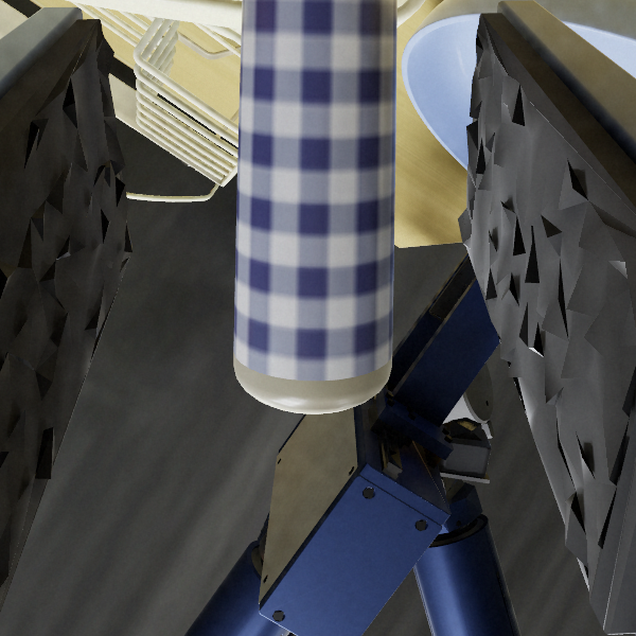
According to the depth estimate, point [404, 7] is 0.12 m from the camera.
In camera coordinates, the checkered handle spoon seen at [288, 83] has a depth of 0.07 m.
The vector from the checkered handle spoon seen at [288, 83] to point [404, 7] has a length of 0.06 m.
